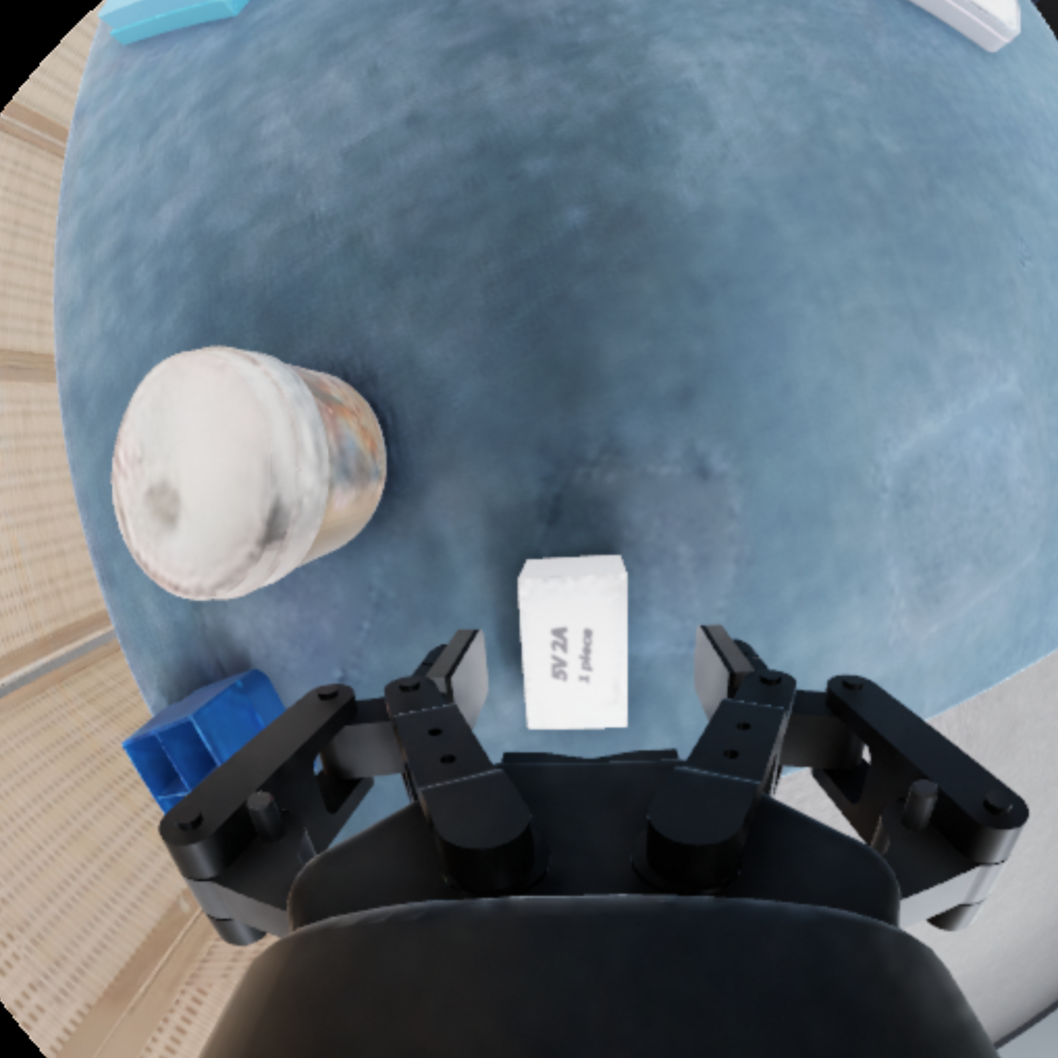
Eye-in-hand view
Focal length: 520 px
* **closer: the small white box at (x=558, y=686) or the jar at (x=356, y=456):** jar
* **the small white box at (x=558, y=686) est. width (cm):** 3.6
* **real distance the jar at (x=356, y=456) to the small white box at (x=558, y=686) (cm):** 10.3
